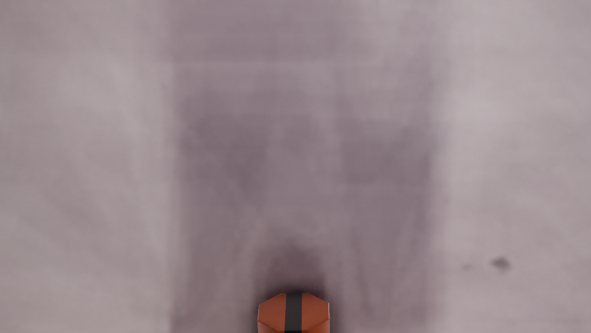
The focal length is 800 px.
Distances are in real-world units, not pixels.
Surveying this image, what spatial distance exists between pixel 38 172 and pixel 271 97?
0.145 ft

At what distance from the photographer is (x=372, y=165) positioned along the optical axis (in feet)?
0.467

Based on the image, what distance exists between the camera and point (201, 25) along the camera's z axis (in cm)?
13.3

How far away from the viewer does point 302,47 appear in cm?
13.4

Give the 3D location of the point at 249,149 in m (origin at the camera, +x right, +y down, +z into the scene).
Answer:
(-0.008, -0.003, 0.142)

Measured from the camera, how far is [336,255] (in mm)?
149

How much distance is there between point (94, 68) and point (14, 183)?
0.027m

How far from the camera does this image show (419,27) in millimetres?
133

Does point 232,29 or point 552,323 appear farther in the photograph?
point 552,323

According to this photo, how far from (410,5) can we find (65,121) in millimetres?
62

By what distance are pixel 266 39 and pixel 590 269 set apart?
0.075 meters

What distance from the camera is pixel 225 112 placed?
0.139 metres

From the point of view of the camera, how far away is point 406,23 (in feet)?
0.435

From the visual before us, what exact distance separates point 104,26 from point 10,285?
0.055 metres

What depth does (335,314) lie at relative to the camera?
0.506ft

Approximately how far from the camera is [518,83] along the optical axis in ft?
0.447

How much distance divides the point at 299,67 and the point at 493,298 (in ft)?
0.193

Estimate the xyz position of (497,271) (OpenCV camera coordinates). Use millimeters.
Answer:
(38, 20, 150)

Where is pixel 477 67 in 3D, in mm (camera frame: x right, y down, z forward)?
(31, -17, 135)

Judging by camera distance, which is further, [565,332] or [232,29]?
[565,332]
